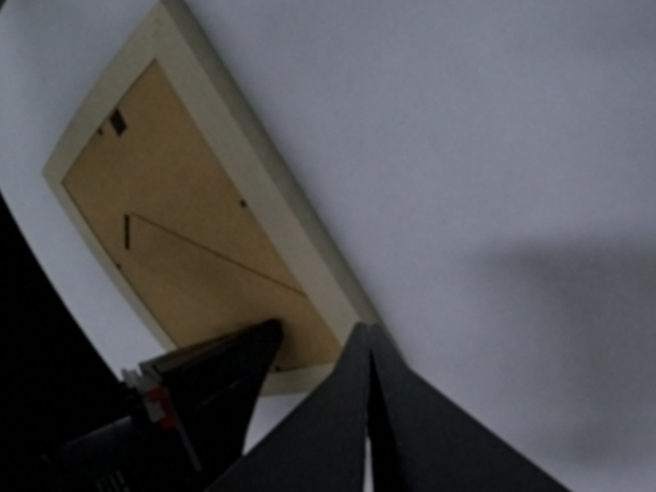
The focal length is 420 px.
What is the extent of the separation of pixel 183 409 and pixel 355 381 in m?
0.15

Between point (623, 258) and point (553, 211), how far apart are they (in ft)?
0.14

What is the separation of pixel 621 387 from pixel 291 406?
24.9 centimetres

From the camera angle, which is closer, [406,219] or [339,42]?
[339,42]

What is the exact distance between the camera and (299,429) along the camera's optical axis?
0.176 feet

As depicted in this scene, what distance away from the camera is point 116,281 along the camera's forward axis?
0.31 metres

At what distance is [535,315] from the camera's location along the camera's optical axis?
0.646 feet

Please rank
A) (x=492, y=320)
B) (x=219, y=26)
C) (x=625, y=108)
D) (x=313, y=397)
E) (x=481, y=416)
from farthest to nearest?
(x=481, y=416)
(x=492, y=320)
(x=219, y=26)
(x=625, y=108)
(x=313, y=397)

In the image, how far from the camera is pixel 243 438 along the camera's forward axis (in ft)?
0.69

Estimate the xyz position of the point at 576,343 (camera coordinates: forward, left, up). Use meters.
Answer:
(0.194, -0.133, -0.050)

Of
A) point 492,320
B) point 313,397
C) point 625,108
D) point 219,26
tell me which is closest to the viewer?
point 313,397

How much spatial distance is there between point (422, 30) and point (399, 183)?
72 mm

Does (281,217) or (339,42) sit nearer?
(339,42)

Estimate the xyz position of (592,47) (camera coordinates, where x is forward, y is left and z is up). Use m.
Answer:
(0.129, -0.101, 0.080)

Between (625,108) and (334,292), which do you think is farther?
(334,292)

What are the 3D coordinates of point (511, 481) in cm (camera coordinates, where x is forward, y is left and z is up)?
(3.9, -2.1, -2.6)

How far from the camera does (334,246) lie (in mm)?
224

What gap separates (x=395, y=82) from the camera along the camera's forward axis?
17.1cm

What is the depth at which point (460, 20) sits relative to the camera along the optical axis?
5.78 inches

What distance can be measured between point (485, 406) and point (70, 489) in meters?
0.24

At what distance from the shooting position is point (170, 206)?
9.46 inches

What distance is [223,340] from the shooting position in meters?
0.22

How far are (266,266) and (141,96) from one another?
12.0 centimetres
